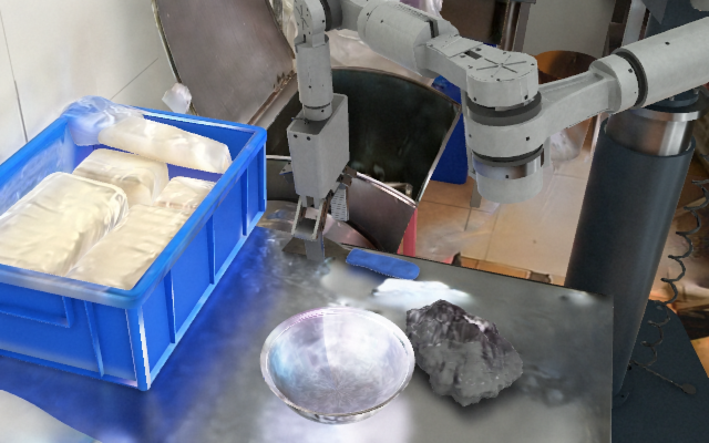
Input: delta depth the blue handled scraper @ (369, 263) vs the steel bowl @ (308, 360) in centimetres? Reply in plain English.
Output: The range offset of the blue handled scraper @ (369, 263) beyond the steel bowl @ (308, 360) is 16.0 centimetres.
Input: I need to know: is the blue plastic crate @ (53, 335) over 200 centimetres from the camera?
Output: No.
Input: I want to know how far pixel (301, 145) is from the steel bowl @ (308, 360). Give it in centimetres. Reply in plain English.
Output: Measured point to point, pixel (301, 145) and the steel bowl @ (308, 360) are 26.4 centimetres apart.
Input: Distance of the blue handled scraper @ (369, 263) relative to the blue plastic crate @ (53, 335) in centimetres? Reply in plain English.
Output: Taking depth into account, the blue plastic crate @ (53, 335) and the blue handled scraper @ (369, 263) are 43.3 centimetres apart.
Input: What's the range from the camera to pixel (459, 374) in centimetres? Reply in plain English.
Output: Pixel (459, 374) has a depth from the camera of 99.6 centimetres.
